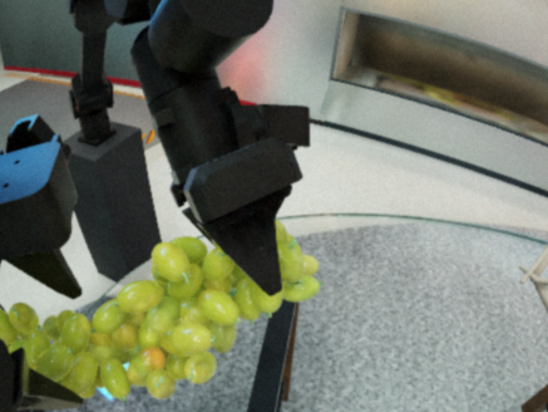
Camera-to-surface at [102, 343] range? Round it. 23 cm
What's the as-the-crow-flies distance from the surface at [533, 113] to the surface at [198, 98]? Round it. 175 cm
I'm wondering how far the surface at [507, 50] is from the surface at [462, 75]. Round it. 38 cm
The surface at [198, 98] is less than 18 cm from camera, true? Yes or no? no
How far into the scene is the surface at [507, 50], counting from the camera? Round it. 111 cm
